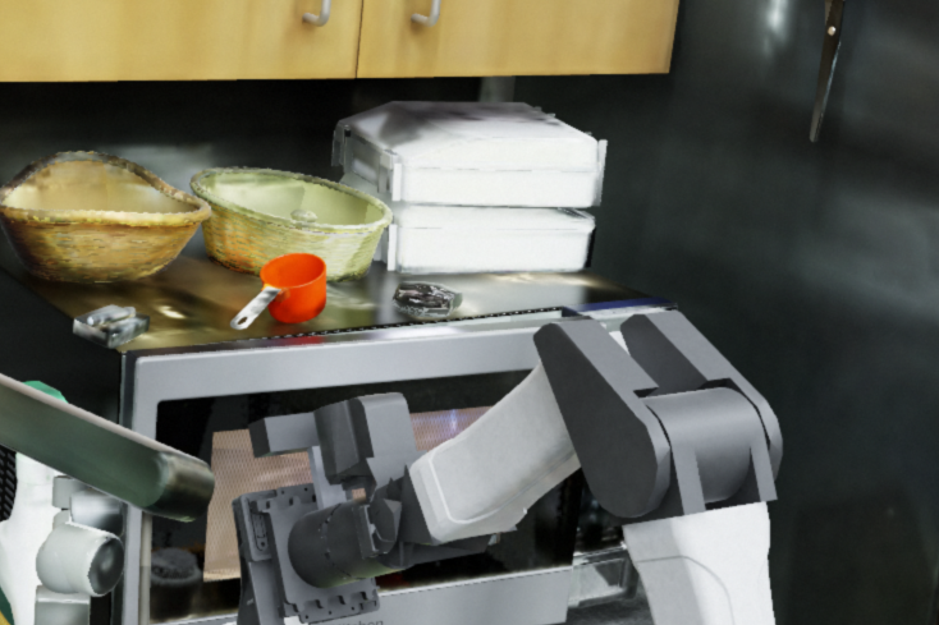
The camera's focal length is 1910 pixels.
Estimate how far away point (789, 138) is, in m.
1.695
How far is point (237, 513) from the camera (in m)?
1.403
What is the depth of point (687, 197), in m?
1.834
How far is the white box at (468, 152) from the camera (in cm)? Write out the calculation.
Real size ≈ 28.0 cm
Endpoints: (332, 149), (604, 156)
Size in pixels = √((604 − 332)² + (156 − 149)²) = 272 px
Distance from the camera = focal length × real size ÷ size in pixels = 1910 × 28.0 ÷ 272 = 196.6 cm
